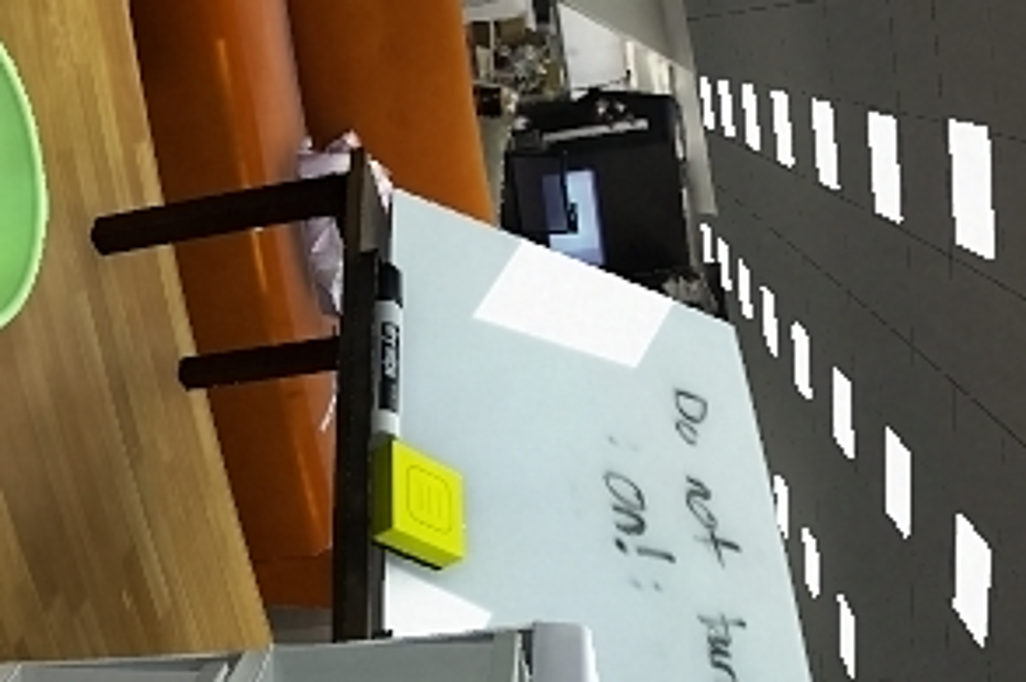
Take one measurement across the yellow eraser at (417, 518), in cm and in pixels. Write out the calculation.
Real size ≈ 5.4 cm
Edge pixels: (416, 562), (420, 454)
Size in pixels = √((420 - 416)² + (562 - 454)²) = 108 px
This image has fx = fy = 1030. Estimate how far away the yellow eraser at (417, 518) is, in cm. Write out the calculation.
Depth = focal length × real size / size in pixels = 1030 × 5.4 / 108 = 51.5 cm
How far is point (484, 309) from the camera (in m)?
0.65
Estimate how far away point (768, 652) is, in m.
0.61
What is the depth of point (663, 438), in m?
0.67
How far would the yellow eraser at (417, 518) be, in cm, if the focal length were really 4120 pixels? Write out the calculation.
Depth = focal length × real size / size in pixels = 4120 × 5.4 / 108 = 206.0 cm
